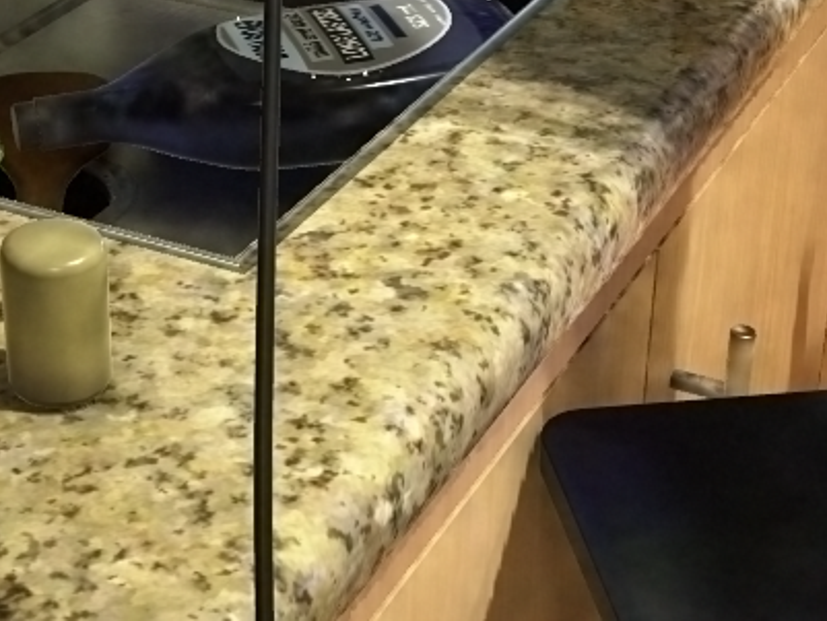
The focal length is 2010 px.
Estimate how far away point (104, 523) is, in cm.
51.8
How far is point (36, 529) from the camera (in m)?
0.515
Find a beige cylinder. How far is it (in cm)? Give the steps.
Position in the image: (50, 296)
Edges: (50, 218), (62, 408)
Span in the image = √((62 − 50)² + (408 − 218)²) = 190 px
Physical span ≈ 5.3 cm
Distance from the camera = focal length × physical span / span in the image = 2010 × 5.3 / 190 = 56.1 cm
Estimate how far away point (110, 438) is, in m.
0.552
